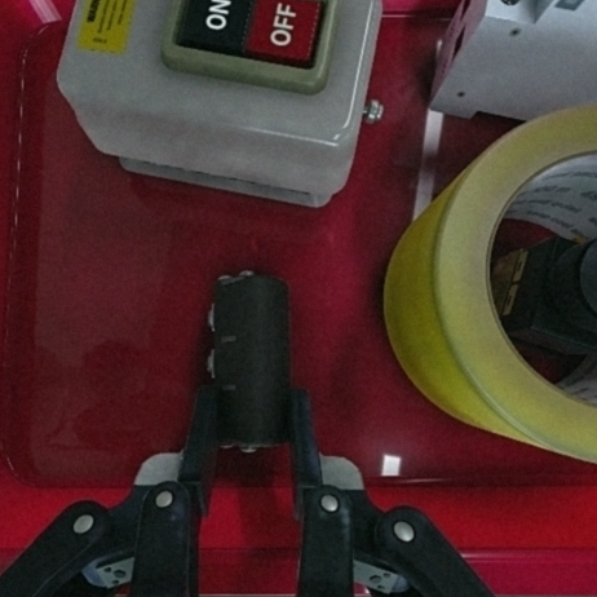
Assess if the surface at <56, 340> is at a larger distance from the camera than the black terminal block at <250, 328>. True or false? True.
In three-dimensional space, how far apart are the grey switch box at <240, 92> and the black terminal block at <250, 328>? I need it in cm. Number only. 7.5
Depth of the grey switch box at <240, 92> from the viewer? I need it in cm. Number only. 12.0
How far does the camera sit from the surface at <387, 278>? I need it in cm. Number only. 16.3
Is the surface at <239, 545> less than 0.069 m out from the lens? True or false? False.
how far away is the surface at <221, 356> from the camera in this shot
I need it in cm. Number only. 12.6
